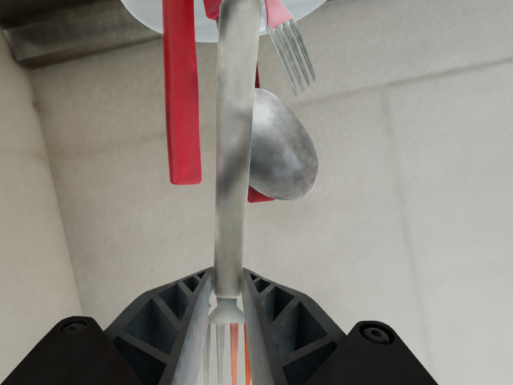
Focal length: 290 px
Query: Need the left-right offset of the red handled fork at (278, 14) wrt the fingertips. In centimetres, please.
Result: Lining my fingers up with the red handled fork at (278, 14) takes a sideways move of 2.1 cm right.
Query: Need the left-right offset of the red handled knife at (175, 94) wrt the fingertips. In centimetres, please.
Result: Lining my fingers up with the red handled knife at (175, 94) takes a sideways move of 2.5 cm left.
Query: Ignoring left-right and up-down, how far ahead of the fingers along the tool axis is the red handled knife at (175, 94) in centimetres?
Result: The axial distance from the jaws to the red handled knife at (175, 94) is 3.8 cm.
